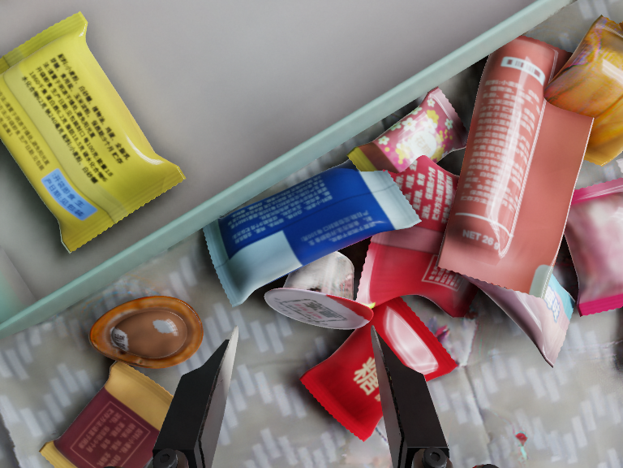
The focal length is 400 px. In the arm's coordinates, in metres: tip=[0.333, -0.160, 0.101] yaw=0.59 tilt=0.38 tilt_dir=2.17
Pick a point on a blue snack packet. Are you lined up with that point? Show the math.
Blue snack packet: pixel (248, 238)
Spot straight below the gripper: (305, 316)
Gap right in the image ≈ -0.025 m
Gap up in the image ≈ 0.037 m
Image right, in the arm's axes = (cos(yaw), sin(yaw)) = (cos(0.59), sin(0.59)) = (0.831, 0.556)
Image up, in the arm's axes = (-sin(yaw), cos(yaw)) = (-0.556, 0.831)
Move = gap right · image right + gap up · image up = -0.025 · (0.831, 0.556) + 0.037 · (-0.556, 0.831) = (-0.041, 0.017) m
Goal = tip + move = (0.333, -0.160) + (-0.041, 0.017) = (0.292, -0.143) m
Length of the move = √((-0.041)² + 0.017²) = 0.044 m
Lined up (within 0.02 m)? 0.044 ≥ 0.02, so no
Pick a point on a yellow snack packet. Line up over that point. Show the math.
Yellow snack packet: pixel (83, 150)
Spot straight below the gripper: (305, 316)
Gap right in the image ≈ -0.092 m
Gap up in the image ≈ 0.073 m
Image right, in the arm's axes = (cos(yaw), sin(yaw)) = (cos(0.59), sin(0.59)) = (0.831, 0.556)
Image up, in the arm's axes = (-sin(yaw), cos(yaw)) = (-0.556, 0.831)
Move = gap right · image right + gap up · image up = -0.092 · (0.831, 0.556) + 0.073 · (-0.556, 0.831) = (-0.117, 0.010) m
Goal = tip + move = (0.333, -0.160) + (-0.117, 0.010) = (0.216, -0.150) m
Length of the move = √((-0.117)² + 0.010²) = 0.117 m
Lined up to begin with (within 0.02 m)? 0.117 ≥ 0.02, so no
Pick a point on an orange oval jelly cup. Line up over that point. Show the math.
Orange oval jelly cup: pixel (142, 327)
Spot straight below the gripper: (305, 316)
Gap right in the image ≈ -0.072 m
Gap up in the image ≈ -0.002 m
Image right, in the arm's axes = (cos(yaw), sin(yaw)) = (cos(0.59), sin(0.59)) = (0.831, 0.556)
Image up, in the arm's axes = (-sin(yaw), cos(yaw)) = (-0.556, 0.831)
Move = gap right · image right + gap up · image up = -0.072 · (0.831, 0.556) + (-0.002) · (-0.556, 0.831) = (-0.059, -0.042) m
Goal = tip + move = (0.333, -0.160) + (-0.059, -0.042) = (0.274, -0.202) m
Length of the move = √((-0.059)² + (-0.042)²) = 0.072 m
Lined up to begin with (within 0.02 m)? 0.072 ≥ 0.02, so no
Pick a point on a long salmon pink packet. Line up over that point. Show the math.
Long salmon pink packet: pixel (511, 249)
Spot straight below the gripper: (305, 316)
Gap right in the image ≈ 0.082 m
Gap up in the image ≈ 0.033 m
Image right, in the arm's axes = (cos(yaw), sin(yaw)) = (cos(0.59), sin(0.59)) = (0.831, 0.556)
Image up, in the arm's axes = (-sin(yaw), cos(yaw)) = (-0.556, 0.831)
Move = gap right · image right + gap up · image up = 0.082 · (0.831, 0.556) + 0.033 · (-0.556, 0.831) = (0.050, 0.073) m
Goal = tip + move = (0.333, -0.160) + (0.050, 0.073) = (0.383, -0.087) m
Length of the move = √(0.050² + 0.073²) = 0.088 m
Lined up to begin with (within 0.02 m)? 0.088 ≥ 0.02, so no
